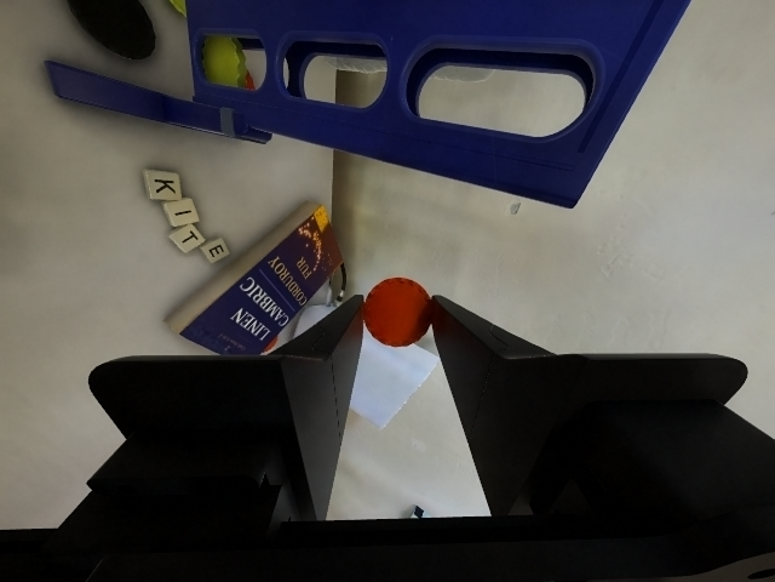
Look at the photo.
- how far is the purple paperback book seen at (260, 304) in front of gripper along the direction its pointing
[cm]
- 13.8 centimeters
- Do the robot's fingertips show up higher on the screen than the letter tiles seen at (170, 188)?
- no
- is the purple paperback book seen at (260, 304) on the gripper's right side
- no
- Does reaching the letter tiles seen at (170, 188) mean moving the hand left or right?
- left
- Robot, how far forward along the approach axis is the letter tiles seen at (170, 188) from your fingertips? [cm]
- 10.1 centimeters
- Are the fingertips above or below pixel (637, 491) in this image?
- above
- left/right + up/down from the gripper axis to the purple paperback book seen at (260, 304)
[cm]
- 13.9 centimeters to the left and 7.6 centimeters down
